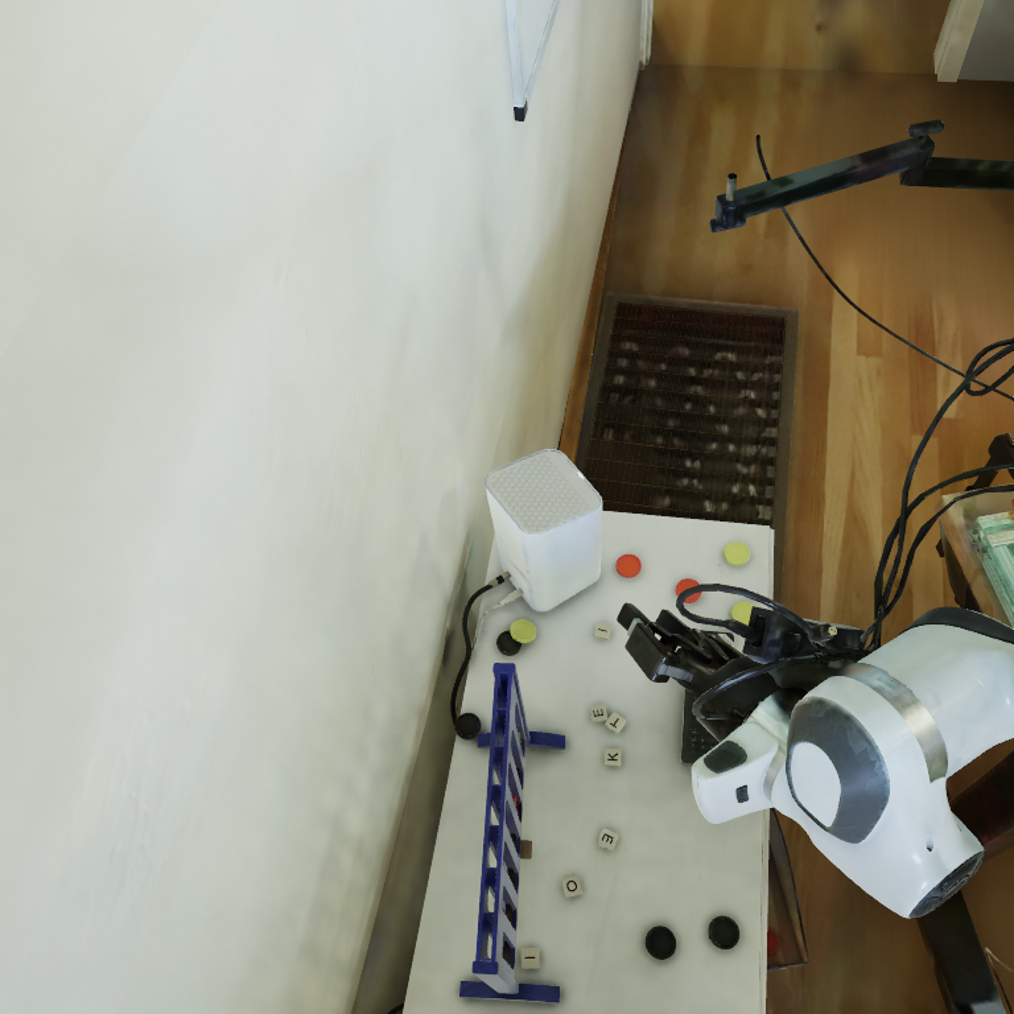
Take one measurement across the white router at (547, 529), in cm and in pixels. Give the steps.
Physical size ≈ 12.7 cm
Edge pixels: (495, 532), (601, 527)
Size in pixels = √((601 − 495)² + (532 − 527)²) = 106 px
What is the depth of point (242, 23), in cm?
50.4
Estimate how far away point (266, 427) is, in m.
0.599
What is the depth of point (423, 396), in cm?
94.7
